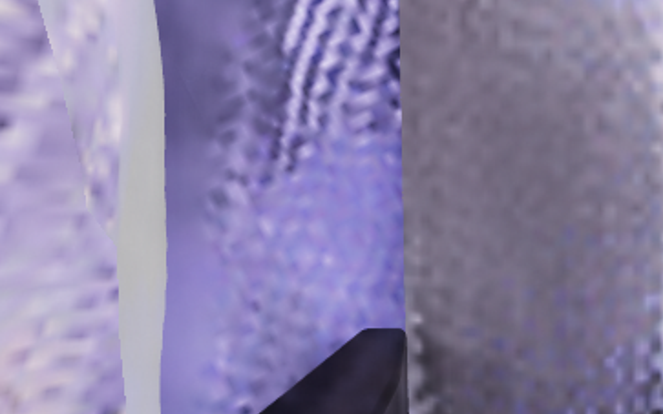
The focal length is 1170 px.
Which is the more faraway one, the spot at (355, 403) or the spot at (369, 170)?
spot at (369, 170)
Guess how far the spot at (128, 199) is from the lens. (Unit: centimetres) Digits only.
10.1
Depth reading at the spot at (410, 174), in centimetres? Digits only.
10.6
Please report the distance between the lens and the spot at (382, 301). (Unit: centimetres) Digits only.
11.6
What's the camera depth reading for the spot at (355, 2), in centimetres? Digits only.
11.5
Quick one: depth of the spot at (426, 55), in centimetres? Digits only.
10.4
